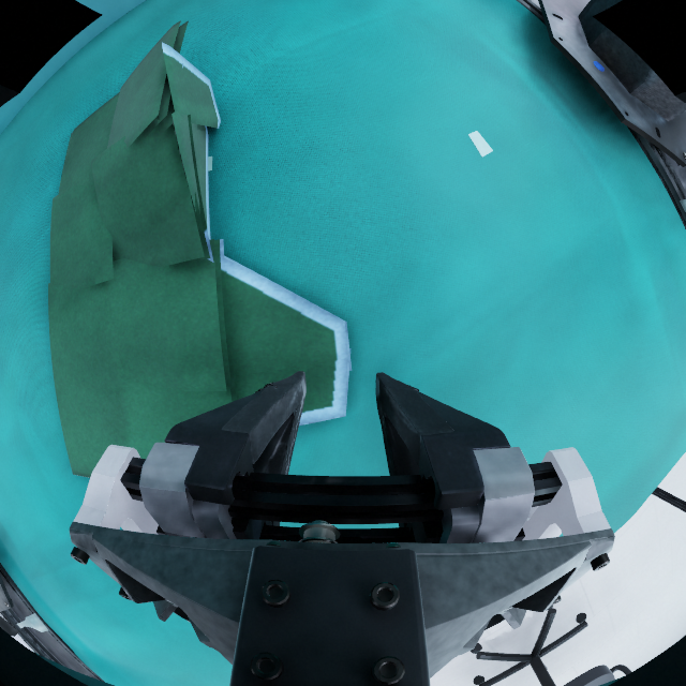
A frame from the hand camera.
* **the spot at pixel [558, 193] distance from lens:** 19.0 cm
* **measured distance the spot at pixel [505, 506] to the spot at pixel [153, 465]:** 8.9 cm
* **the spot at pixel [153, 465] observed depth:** 7.3 cm
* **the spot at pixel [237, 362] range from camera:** 19.0 cm
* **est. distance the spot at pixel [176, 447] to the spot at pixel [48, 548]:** 34.3 cm
